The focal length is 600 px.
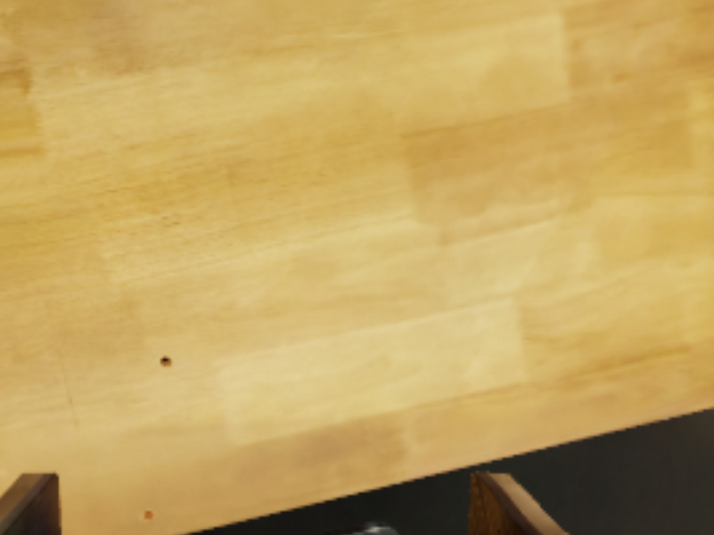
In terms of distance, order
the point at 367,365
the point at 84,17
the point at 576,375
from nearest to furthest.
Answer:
the point at 84,17 < the point at 367,365 < the point at 576,375

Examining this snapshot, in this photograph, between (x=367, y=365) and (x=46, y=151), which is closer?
(x=46, y=151)

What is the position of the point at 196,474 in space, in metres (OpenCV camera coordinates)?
(-0.136, 0.174, 0.486)

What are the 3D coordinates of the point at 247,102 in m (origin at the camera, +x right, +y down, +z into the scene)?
(-0.088, -0.127, 0.465)

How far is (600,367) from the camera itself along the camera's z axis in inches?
22.97

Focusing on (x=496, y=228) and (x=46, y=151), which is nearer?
(x=46, y=151)

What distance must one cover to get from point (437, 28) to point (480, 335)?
257 millimetres

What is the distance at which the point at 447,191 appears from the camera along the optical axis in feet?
1.711

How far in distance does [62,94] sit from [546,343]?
452 millimetres

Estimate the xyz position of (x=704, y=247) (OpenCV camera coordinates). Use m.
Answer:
(0.302, -0.016, 0.599)

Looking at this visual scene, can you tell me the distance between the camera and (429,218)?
0.520 meters

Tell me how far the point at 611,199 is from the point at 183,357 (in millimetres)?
389

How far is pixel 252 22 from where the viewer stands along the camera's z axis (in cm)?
46.0

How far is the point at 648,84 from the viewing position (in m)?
0.563

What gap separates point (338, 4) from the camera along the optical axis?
0.478 m

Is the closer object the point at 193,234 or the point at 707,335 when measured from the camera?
the point at 193,234

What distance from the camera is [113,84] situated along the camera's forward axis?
43.4cm

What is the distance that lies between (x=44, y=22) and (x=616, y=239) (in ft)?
1.642

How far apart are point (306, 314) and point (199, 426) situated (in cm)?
12.9

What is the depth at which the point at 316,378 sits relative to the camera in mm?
507

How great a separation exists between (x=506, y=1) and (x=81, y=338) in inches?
17.08

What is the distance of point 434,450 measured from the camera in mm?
546

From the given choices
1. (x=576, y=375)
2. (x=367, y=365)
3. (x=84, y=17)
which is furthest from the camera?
(x=576, y=375)
